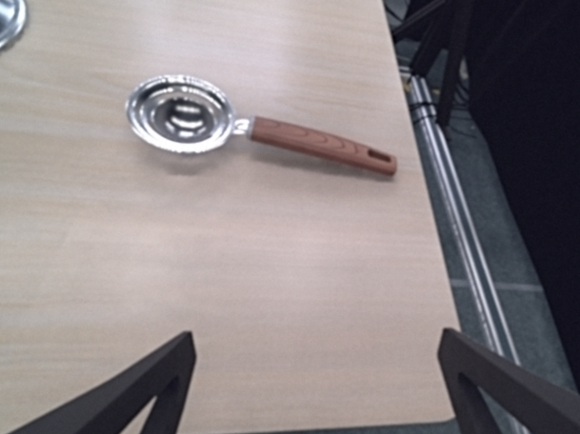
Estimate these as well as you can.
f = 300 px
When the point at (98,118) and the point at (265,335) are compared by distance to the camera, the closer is the point at (265,335).
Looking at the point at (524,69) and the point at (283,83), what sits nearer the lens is the point at (283,83).
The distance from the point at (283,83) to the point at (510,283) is 1023 mm.
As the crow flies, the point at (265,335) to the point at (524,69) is 1281 mm.
